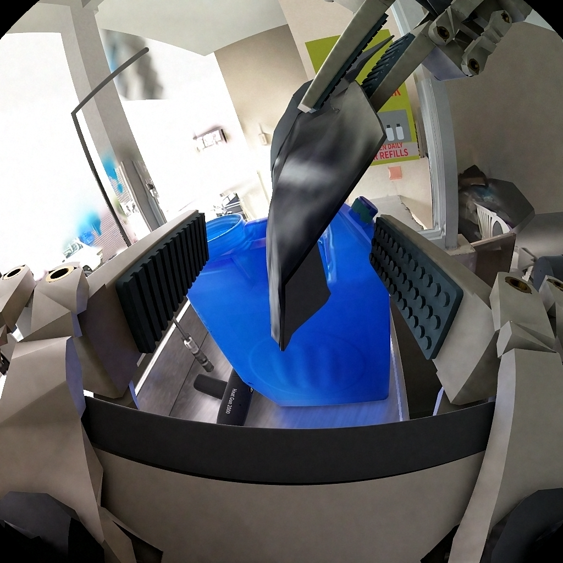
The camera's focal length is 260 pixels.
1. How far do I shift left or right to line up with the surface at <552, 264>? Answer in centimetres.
right 38.9
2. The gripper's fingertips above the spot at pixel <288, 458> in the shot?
yes
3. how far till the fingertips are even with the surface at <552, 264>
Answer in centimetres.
11.8
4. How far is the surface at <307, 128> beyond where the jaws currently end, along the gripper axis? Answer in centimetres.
1.0
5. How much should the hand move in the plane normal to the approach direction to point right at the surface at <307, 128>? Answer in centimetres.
right 0.7 and up 4.1
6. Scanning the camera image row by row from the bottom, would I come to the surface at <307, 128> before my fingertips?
no
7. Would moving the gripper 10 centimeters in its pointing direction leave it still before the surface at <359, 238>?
yes
